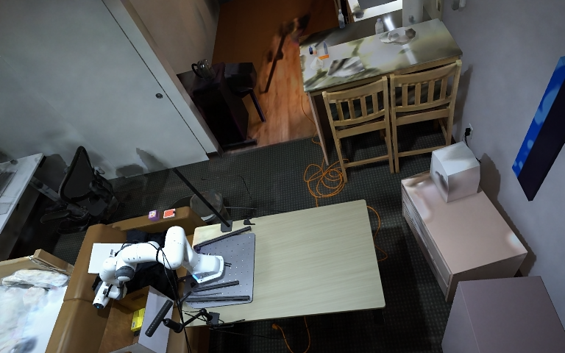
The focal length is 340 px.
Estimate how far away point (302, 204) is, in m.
3.29
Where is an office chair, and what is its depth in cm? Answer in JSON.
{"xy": [85, 203], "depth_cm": 314.4}
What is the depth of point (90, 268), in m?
2.44
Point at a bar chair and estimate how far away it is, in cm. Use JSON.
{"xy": [336, 123], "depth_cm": 276.1}
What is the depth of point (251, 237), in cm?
229.3
